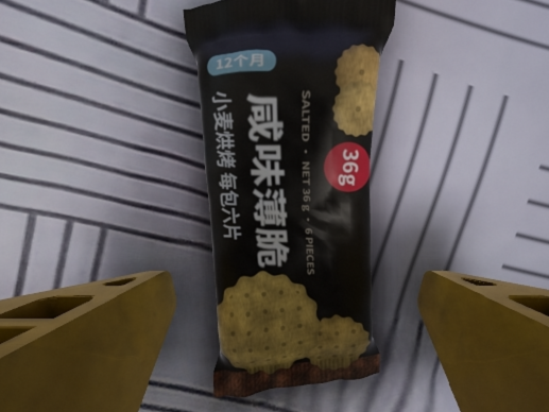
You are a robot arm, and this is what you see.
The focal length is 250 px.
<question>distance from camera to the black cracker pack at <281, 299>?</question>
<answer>8.0 cm</answer>
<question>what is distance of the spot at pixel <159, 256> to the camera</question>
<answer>9.7 cm</answer>
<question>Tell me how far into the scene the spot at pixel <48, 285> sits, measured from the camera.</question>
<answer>9.5 cm</answer>
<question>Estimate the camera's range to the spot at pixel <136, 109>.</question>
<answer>9.2 cm</answer>
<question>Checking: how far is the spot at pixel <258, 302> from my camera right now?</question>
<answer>8.0 cm</answer>
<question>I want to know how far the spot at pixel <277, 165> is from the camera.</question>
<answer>7.6 cm</answer>
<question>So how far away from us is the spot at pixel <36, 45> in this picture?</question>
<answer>8.3 cm</answer>
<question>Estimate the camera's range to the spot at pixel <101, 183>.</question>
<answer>9.4 cm</answer>
